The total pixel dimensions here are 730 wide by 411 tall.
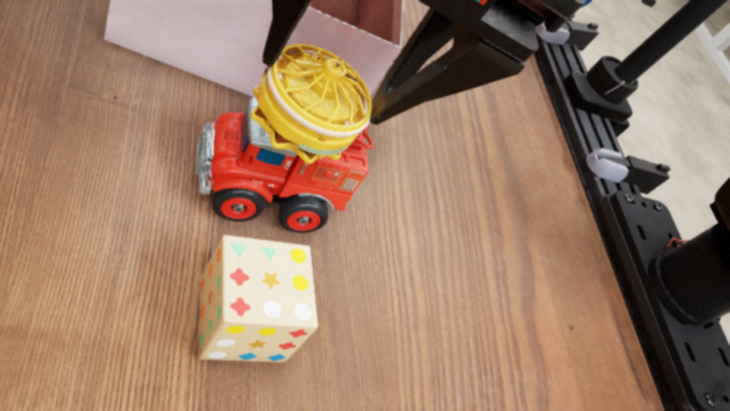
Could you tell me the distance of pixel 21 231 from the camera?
32.0 cm

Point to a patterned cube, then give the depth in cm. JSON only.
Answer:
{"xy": [247, 312], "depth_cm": 29.6}

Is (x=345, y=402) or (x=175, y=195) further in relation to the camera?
(x=175, y=195)

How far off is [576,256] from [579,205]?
67 mm

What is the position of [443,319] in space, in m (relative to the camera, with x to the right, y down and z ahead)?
(0.054, 0.078, 0.416)

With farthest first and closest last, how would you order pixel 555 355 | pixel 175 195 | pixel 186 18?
1. pixel 555 355
2. pixel 186 18
3. pixel 175 195

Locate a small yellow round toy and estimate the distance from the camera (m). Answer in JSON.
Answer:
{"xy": [302, 104], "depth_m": 0.250}

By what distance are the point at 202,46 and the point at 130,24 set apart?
1.92 inches

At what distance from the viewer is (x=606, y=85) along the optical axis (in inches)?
25.15

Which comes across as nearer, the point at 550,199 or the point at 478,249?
the point at 478,249

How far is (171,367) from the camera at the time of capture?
12.39 inches

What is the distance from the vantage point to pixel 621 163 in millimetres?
583

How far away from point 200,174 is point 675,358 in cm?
37.5

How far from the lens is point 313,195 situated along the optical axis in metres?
0.38

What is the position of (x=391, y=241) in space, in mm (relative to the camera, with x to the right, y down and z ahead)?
(19, 26, 435)

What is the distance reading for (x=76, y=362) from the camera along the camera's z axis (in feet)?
0.97

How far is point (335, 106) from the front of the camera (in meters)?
0.26

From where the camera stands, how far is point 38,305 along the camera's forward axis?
30.2 centimetres

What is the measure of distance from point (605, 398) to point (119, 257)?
349 mm
